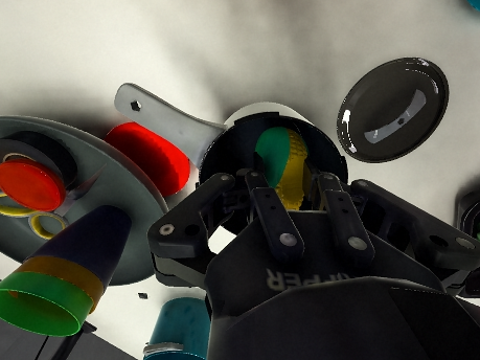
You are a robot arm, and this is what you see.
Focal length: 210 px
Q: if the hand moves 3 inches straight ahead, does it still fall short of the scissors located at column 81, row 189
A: no
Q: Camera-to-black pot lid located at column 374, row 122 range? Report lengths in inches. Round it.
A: 8 inches
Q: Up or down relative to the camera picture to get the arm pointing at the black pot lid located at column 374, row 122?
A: up
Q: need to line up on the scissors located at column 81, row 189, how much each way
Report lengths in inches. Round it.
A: left by 9 inches and down by 2 inches
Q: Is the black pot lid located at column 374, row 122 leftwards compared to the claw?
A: no
